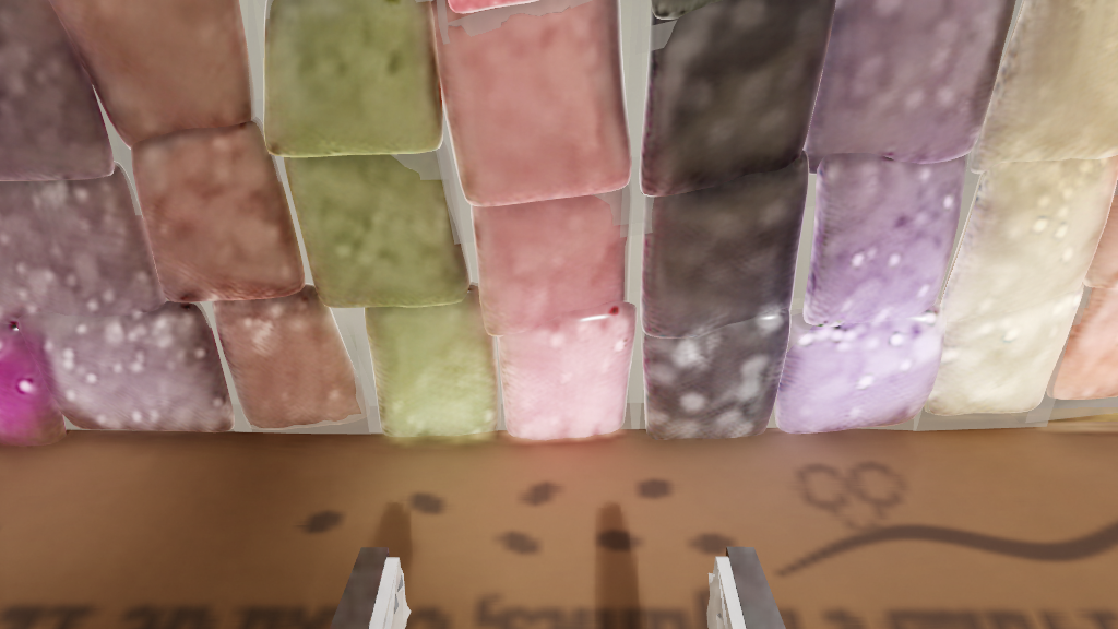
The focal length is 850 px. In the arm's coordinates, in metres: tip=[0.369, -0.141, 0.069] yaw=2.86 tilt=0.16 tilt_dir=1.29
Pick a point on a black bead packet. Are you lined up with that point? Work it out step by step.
Black bead packet: pixel (659, 34)
Spot straight below the gripper: (558, 259)
Error right in the image: about 0.023 m
Error up in the image: about 0.057 m
Image right, in the arm's axes = (cos(yaw), sin(yaw)) = (cos(2.86), sin(2.86)) = (-0.961, 0.278)
Image up, in the arm's axes = (-sin(yaw), cos(yaw)) = (-0.278, -0.961)
Move = error right * image right + error up * image up = 0.023 * (-0.961, 0.278) + 0.057 * (-0.278, -0.961) = (-0.038, -0.048) m
New position = tip + move = (0.369, -0.141) + (-0.038, -0.048) = (0.331, -0.189) m
Length of the move = sqrt((-0.038)^2 + (-0.048)^2) = 0.061 m
Lined up (within 0.02 m)? 0.061 >= 0.02, so no
